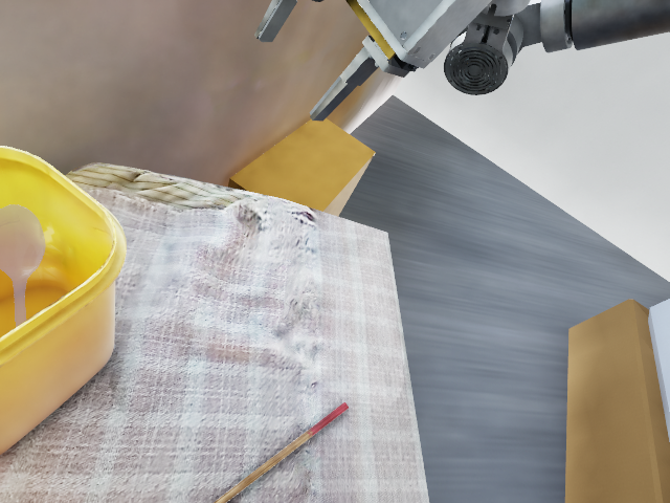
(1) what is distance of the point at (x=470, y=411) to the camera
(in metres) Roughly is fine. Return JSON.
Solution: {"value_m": 1.3}
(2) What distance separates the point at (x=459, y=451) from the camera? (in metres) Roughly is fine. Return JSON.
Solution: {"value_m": 1.2}
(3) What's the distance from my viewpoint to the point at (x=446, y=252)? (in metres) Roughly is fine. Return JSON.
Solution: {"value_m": 1.7}
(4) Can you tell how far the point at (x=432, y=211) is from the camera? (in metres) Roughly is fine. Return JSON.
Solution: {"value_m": 1.9}
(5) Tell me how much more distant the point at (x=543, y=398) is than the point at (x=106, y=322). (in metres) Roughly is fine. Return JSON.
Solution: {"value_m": 1.2}
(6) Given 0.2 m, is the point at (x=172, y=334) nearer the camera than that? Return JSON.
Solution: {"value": false}
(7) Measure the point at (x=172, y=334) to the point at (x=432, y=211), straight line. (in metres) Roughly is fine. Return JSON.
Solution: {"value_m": 1.7}
